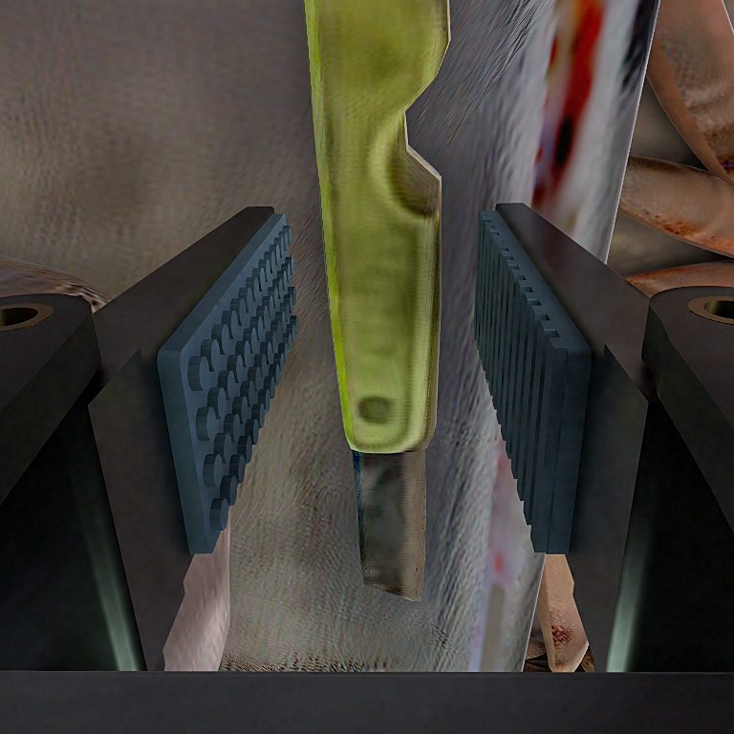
- tcp to point (11, 138) along the approach axis, how far
- 1.7 centimeters ahead.
- Q: fingertip offset to point (466, 664) in gripper frame?
- Looks like 2.5 centimeters to the right, 14.0 centimeters down and 4.5 centimeters forward.
- What lateral offset separates point (11, 138) from the gripper's fingertips?
- Roughly 6.8 centimeters to the left.
